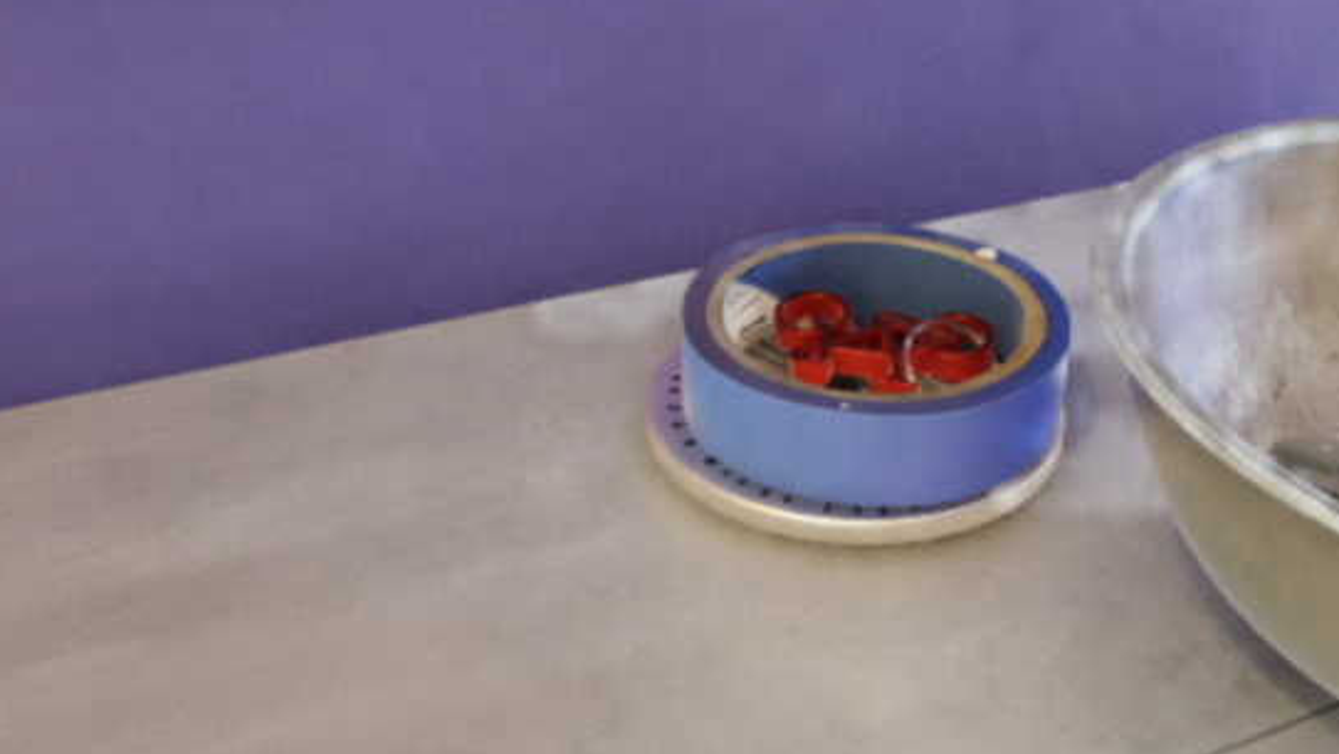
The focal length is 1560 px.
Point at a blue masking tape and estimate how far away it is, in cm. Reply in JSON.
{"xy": [734, 292], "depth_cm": 38.7}
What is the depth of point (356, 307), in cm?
44.2
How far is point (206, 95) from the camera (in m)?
0.393
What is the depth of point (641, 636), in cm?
32.0
